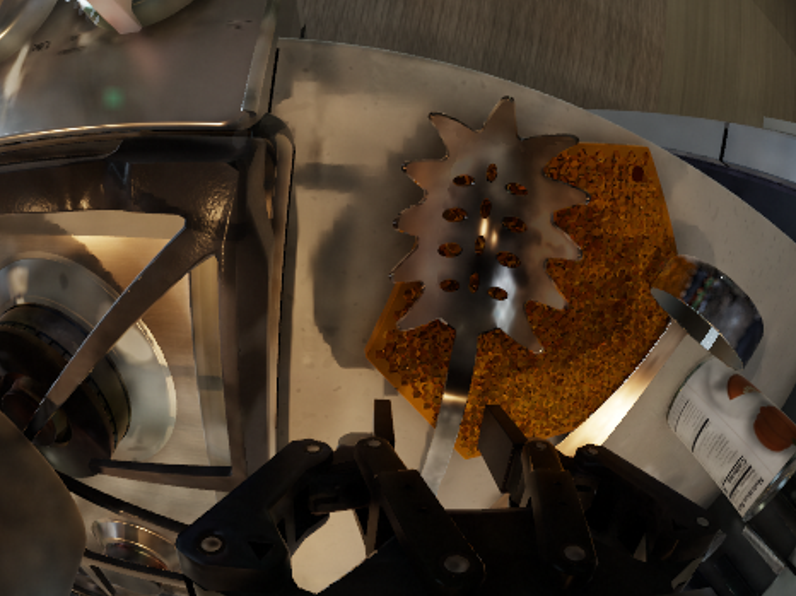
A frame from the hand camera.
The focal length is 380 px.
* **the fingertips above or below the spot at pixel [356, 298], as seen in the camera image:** Below
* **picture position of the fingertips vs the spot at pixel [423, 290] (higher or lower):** Lower
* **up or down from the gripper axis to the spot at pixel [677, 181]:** Up
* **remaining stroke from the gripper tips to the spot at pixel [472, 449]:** 0.041 m
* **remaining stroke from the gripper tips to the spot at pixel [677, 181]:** 0.009 m
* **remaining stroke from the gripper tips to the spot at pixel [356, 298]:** 0.009 m
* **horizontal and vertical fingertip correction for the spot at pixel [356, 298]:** Left 0.035 m; up 0.053 m
